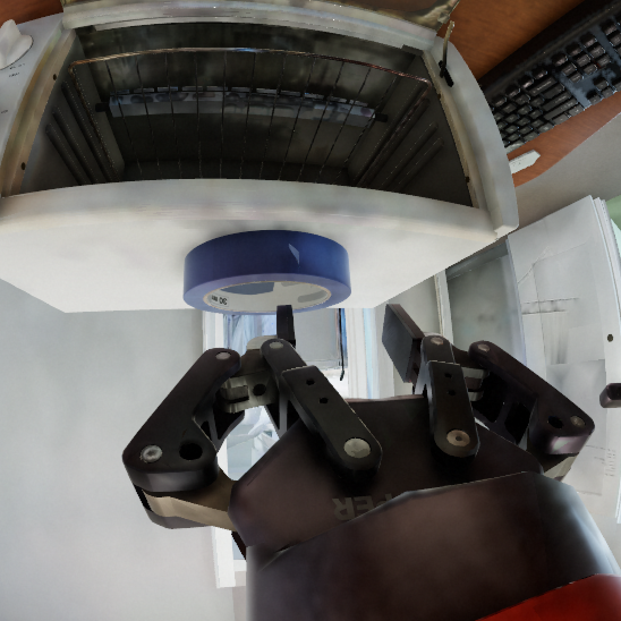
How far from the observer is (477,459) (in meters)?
0.08

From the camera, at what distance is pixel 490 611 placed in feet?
0.09

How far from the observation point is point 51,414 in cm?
135.0

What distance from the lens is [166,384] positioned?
1573 mm

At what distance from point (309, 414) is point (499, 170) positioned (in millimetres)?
201

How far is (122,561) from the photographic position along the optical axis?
50.84 inches

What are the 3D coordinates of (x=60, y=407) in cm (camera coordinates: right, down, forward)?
(-119.7, 45.0, 137.4)

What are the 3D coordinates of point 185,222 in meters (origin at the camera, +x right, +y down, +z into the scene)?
(-0.061, -0.044, 0.165)

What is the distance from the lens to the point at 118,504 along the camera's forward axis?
1.36m

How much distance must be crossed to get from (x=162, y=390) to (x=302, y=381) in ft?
5.45

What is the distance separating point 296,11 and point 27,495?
2055mm

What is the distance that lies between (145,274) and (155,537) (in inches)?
68.26

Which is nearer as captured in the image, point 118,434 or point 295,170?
point 295,170

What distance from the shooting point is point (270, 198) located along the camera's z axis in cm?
16.0

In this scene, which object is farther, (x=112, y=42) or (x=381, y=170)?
(x=381, y=170)

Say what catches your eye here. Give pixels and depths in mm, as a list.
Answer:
- blue masking tape (219, 268): 181 mm
- black keyboard (539, 67): 236 mm

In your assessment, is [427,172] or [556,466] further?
[427,172]

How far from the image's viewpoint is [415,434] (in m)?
0.09
